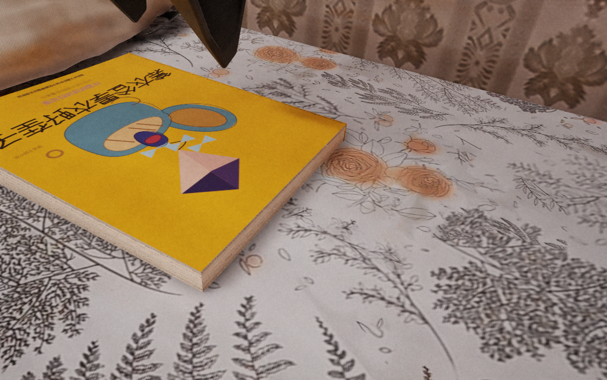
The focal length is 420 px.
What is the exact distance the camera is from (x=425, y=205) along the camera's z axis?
0.227m

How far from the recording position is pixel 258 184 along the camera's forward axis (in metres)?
0.209

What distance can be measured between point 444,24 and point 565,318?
0.966ft

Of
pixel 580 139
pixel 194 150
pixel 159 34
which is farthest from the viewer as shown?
pixel 159 34

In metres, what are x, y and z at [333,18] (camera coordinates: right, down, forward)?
(0.031, -0.175, 0.429)

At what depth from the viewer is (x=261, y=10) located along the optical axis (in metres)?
0.460

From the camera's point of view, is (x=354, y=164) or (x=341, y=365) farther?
(x=354, y=164)

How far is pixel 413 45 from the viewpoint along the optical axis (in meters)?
0.408

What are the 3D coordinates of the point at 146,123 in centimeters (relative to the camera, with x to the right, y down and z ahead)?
(-9.1, -3.9, 24.5)

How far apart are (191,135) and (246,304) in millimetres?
112

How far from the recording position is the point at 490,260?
0.198m

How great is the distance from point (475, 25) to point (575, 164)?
0.166 metres

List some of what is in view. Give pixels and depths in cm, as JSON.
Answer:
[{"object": "yellow book", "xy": [110, 149], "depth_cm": 22.1}]

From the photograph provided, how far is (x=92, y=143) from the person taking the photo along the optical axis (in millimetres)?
224

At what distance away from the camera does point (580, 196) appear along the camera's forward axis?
0.806 feet

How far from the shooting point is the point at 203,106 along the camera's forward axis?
0.267 m

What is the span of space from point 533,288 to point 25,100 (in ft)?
0.961

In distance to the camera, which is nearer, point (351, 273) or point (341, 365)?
point (341, 365)
